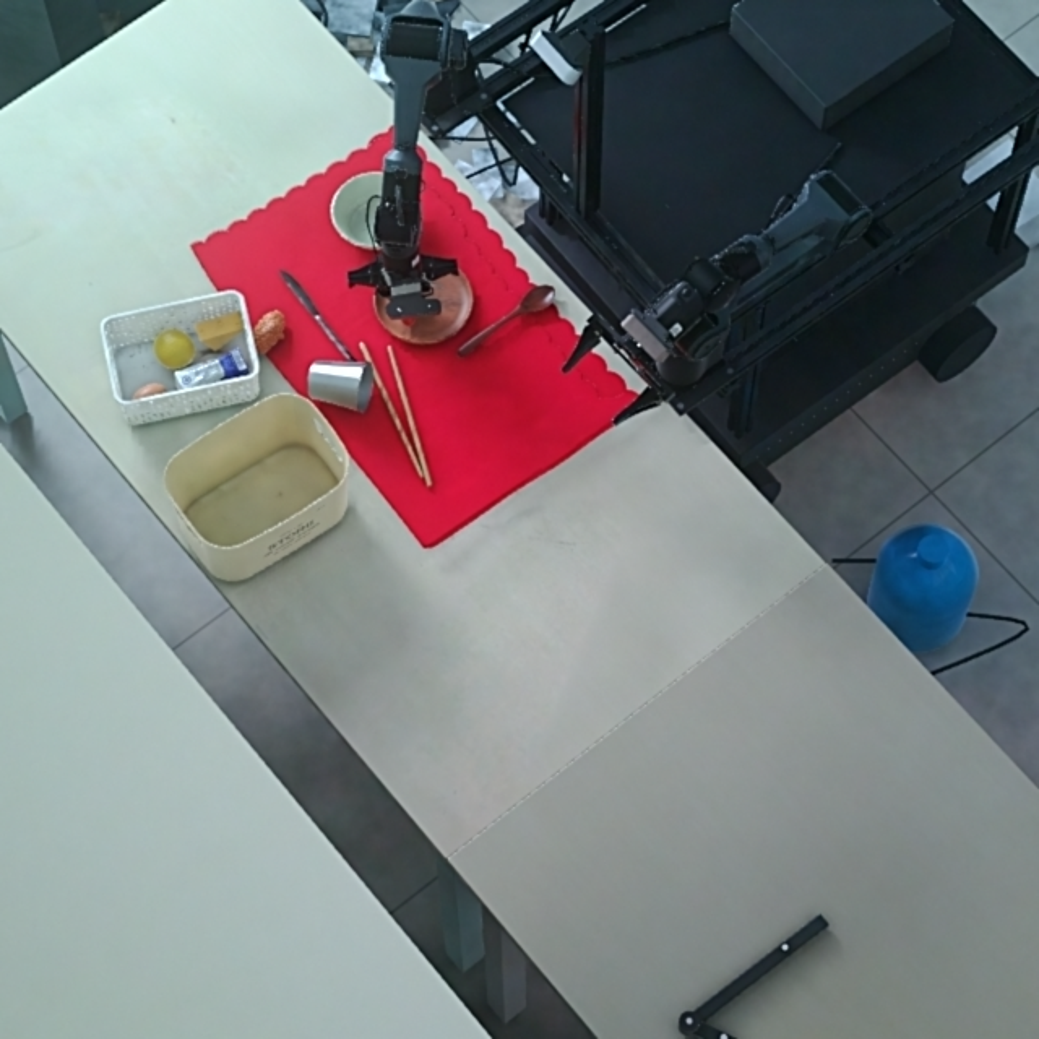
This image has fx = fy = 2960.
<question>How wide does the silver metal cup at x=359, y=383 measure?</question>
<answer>It's about 0.06 m across.</answer>
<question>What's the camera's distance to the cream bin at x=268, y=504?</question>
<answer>The cream bin at x=268, y=504 sits about 4.32 m away.</answer>
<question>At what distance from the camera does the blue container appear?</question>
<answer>It's 4.84 m away.</answer>
